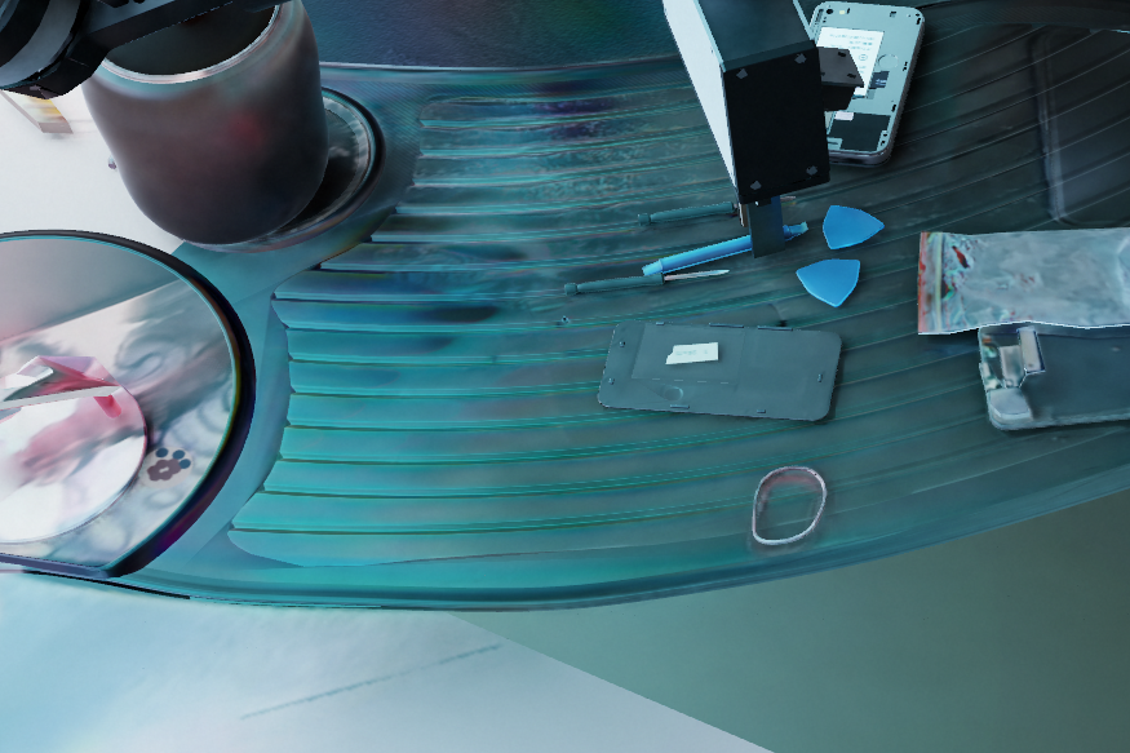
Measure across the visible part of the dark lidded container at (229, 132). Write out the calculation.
Actual span: about 10.8 cm
Edge pixels: (116, 167), (324, 104)
Apparent span = sqrt((324 - 116)^2 + (167 - 104)^2) = 217 px
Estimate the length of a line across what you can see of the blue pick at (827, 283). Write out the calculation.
Actual span: about 2.6 cm
Edge pixels: (801, 283), (855, 283)
Apparent span = 855 - 801 = 54 px
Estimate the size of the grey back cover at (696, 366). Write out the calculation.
Actual span: about 11.2 cm
Edge pixels: (605, 361), (836, 376)
Apparent span = sqrt((836 - 605)^2 + (376 - 361)^2) = 231 px
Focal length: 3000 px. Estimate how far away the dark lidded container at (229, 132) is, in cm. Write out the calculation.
Distance = focal length * actual span / apparent span = 3000 * 10.8 / 217 = 149.3 cm
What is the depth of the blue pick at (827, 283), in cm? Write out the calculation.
Distance = focal length * actual span / apparent span = 3000 * 2.6 / 54 = 144.4 cm
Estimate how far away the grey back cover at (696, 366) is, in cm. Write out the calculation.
Distance = focal length * actual span / apparent span = 3000 * 11.2 / 231 = 145.5 cm
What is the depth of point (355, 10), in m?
1.646
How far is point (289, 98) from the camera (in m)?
1.470
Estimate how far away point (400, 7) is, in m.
1.644
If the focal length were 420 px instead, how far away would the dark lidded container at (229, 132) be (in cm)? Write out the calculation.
Distance = focal length * actual span / apparent span = 420 * 10.8 / 217 = 20.9 cm
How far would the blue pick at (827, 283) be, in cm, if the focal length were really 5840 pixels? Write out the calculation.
Distance = focal length * actual span / apparent span = 5840 * 2.6 / 54 = 281.2 cm
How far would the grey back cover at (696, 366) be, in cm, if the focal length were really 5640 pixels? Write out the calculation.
Distance = focal length * actual span / apparent span = 5640 * 11.2 / 231 = 273.5 cm
